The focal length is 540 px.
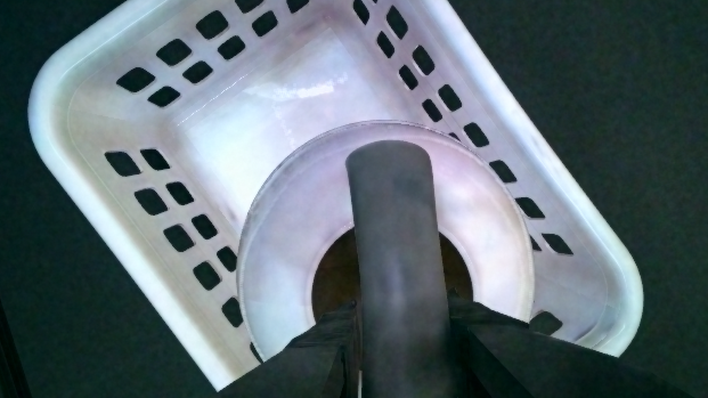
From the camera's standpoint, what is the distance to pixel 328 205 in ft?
0.582

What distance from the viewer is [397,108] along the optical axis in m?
0.358

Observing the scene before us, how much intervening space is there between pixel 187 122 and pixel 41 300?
156mm

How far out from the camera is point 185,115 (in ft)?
1.165

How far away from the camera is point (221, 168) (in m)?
0.359

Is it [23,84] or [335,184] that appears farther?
[23,84]

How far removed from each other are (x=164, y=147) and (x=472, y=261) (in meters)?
0.241

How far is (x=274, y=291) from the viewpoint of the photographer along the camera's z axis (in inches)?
7.14

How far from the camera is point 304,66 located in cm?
35.6

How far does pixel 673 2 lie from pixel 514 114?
204 millimetres

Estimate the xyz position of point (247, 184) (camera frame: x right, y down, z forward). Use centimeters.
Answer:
(-7.1, -1.0, 35.9)

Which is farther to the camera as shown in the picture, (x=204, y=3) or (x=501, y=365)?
(x=204, y=3)

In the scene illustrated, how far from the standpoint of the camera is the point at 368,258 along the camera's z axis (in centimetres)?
12.7

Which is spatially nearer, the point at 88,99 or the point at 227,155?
the point at 88,99

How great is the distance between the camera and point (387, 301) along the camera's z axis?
0.404ft

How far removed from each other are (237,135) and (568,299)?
22.7 cm

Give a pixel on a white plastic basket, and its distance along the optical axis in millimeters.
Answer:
[295,91], 356 millimeters

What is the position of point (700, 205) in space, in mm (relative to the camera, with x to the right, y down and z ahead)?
(240, 5, 368)
